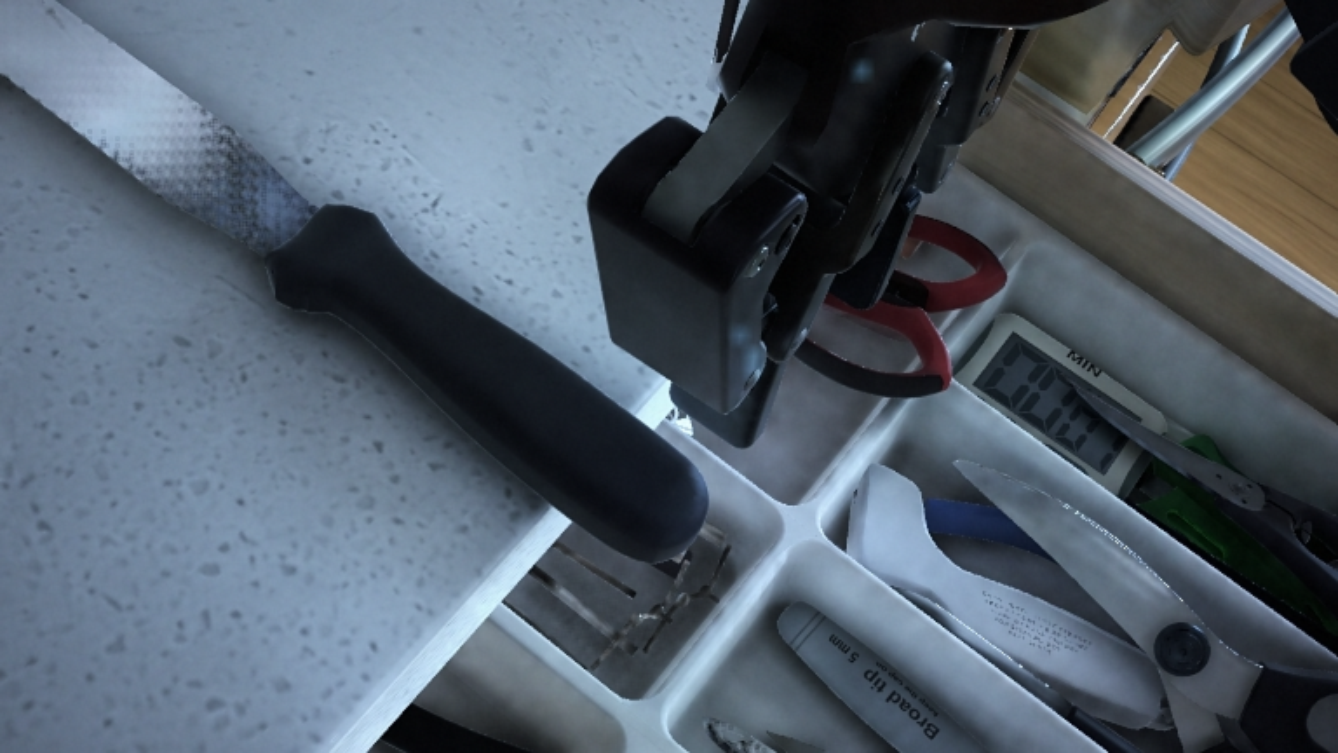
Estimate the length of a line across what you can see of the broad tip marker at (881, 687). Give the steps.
Real size ≈ 2.1 cm
Endpoints: (858, 714), (897, 670)
Size in the image = √((897 − 858)² + (714 − 670)²) = 59 px
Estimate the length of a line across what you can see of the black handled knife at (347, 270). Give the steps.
Real size ≈ 3.0 cm
Endpoints: (315, 313), (383, 223)
Size in the image = √((383 − 315)² + (313 − 223)²) = 113 px
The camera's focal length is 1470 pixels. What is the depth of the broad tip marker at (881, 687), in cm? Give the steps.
Distance from the camera = focal length × real size ÷ size in the image = 1470 × 2.1 ÷ 59 = 52.3 cm
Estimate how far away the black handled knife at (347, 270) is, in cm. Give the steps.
Distance from the camera = focal length × real size ÷ size in the image = 1470 × 3.0 ÷ 113 = 39.0 cm
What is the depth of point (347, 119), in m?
0.423
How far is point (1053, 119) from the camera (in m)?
0.587
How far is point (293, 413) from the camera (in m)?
0.370
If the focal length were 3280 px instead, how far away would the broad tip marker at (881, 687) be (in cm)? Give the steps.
Distance from the camera = focal length × real size ÷ size in the image = 3280 × 2.1 ÷ 59 = 116.7 cm
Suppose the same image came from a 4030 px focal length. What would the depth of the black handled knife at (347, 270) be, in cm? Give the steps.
Distance from the camera = focal length × real size ÷ size in the image = 4030 × 3.0 ÷ 113 = 107.0 cm
